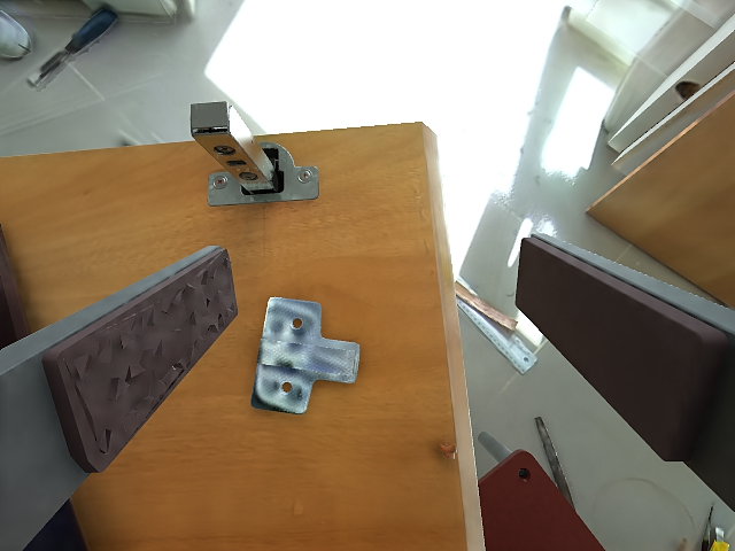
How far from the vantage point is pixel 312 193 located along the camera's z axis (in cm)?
19.6

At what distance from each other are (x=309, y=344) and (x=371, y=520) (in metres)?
0.086

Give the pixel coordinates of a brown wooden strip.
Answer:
(490, 313)

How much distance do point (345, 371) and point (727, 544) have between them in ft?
2.582

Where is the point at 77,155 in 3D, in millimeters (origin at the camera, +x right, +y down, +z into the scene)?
(-171, -71, 208)

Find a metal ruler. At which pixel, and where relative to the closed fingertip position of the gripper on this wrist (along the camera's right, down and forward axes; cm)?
[467, 311], offset (18.2, 6.6, 55.3)

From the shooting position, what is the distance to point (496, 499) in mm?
349

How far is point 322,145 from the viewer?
203 mm

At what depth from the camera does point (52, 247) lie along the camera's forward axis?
19.8 centimetres

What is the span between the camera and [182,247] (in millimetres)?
195

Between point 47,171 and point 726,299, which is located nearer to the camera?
point 47,171

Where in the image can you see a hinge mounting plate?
(335,359)

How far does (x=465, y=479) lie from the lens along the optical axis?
17.1 cm

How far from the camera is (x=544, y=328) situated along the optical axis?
8.1 cm

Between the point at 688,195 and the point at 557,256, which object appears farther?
the point at 688,195

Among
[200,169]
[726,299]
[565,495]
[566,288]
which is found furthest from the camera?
[726,299]

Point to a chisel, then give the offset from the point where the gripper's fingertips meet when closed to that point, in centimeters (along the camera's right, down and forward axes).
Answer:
(86, 36), offset (-62.0, -52.7, 68.2)

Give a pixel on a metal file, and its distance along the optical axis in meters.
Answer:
(548, 450), 0.598 meters

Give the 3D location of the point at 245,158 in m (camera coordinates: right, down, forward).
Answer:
(-0.055, -0.052, 0.158)

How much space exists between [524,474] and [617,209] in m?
0.503

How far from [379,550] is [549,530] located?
27.5cm

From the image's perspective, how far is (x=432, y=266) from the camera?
0.187m
